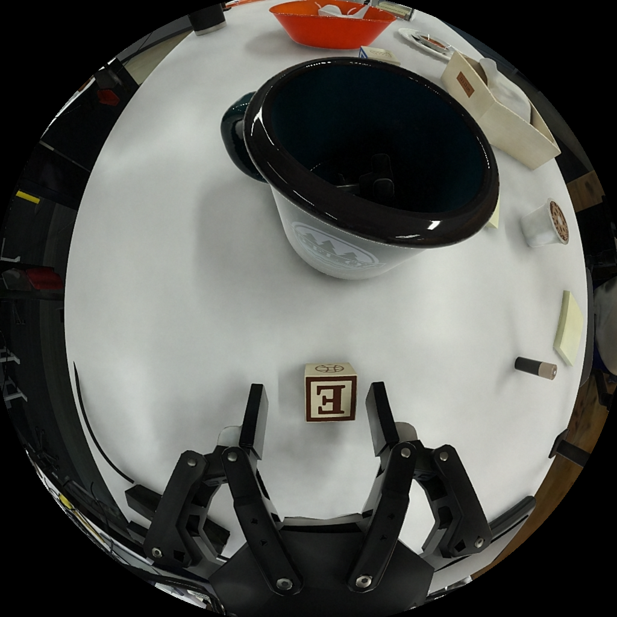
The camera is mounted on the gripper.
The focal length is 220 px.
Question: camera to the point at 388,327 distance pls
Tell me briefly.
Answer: The point at 388,327 sits 144 mm from the camera.

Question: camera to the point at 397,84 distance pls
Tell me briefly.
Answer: The point at 397,84 sits 60 mm from the camera.

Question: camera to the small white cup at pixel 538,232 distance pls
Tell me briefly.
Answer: The small white cup at pixel 538,232 sits 118 mm from the camera.

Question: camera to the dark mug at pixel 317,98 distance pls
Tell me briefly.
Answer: The dark mug at pixel 317,98 sits 72 mm from the camera.

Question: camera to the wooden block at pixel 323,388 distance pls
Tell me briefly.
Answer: The wooden block at pixel 323,388 sits 114 mm from the camera.

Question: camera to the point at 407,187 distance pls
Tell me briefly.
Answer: The point at 407,187 sits 123 mm from the camera.

